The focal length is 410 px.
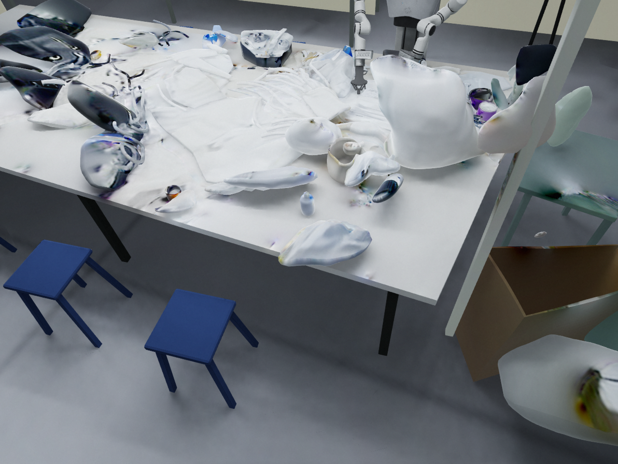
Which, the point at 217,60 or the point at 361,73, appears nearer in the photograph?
the point at 361,73

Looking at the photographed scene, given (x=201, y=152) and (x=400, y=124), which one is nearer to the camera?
(x=400, y=124)

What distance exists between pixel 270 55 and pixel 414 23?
87.1 cm

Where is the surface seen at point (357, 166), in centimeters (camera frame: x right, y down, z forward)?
(20.3, -27.1, 172.7)

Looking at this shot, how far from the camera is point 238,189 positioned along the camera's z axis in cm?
183.2

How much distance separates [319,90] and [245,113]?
42.7 cm

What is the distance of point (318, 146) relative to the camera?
1845mm

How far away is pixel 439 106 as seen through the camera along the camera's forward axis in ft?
4.908

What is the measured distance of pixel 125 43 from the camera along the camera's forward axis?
107.81 inches

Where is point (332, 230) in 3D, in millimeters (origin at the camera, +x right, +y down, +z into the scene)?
(92, -7, 1595)

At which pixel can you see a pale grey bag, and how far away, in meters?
(314, 251), 1.529 meters

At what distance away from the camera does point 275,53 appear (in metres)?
2.523

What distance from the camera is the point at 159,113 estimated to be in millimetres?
2286

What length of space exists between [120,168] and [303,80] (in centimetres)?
107.7

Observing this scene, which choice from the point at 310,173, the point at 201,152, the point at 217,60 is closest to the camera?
the point at 310,173

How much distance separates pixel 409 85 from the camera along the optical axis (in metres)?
1.506

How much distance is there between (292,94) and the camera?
225.3 cm

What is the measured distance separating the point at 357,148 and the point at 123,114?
124.1 cm
